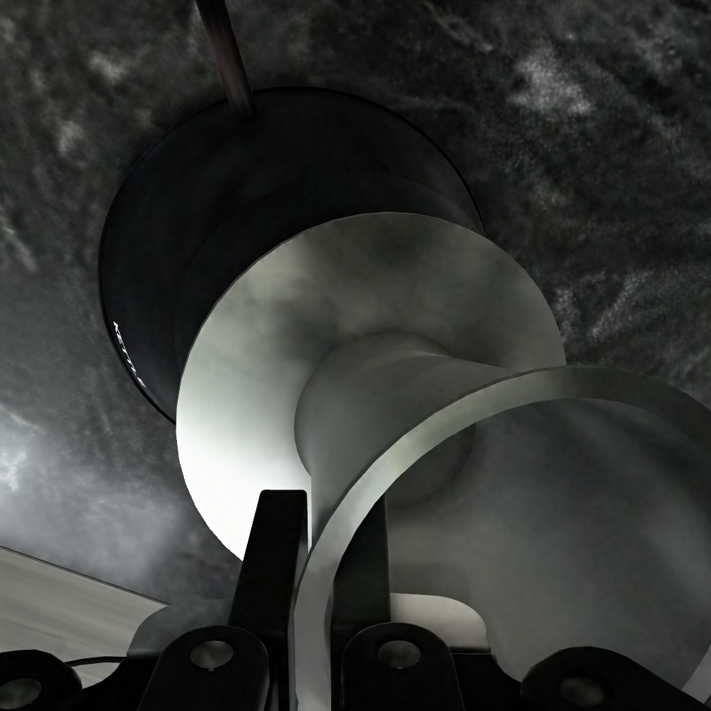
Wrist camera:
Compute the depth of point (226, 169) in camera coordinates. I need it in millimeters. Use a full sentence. Along the camera's viewing axis, point (226, 169) is 262 millimeters out.
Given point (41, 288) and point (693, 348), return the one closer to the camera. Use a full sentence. Comparing how far point (41, 288) and point (693, 348) are from the camera, the nearer is point (41, 288).
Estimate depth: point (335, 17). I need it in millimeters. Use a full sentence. The z-distance from the camera to point (335, 17) is 324 millimeters.
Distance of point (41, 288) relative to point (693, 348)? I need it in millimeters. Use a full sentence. The 3D distance between point (693, 348) and point (41, 288) comes to 302 millimeters.
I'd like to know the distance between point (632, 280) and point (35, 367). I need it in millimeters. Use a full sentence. Between point (632, 280) and point (35, 367), the distance is 268 millimeters.
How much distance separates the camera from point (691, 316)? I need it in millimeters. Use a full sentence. Point (691, 316) sits 404 millimeters from the camera.
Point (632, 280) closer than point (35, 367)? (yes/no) no
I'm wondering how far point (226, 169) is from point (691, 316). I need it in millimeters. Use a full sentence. The straight-line distance between point (691, 316) and point (226, 169) is 251 millimeters.
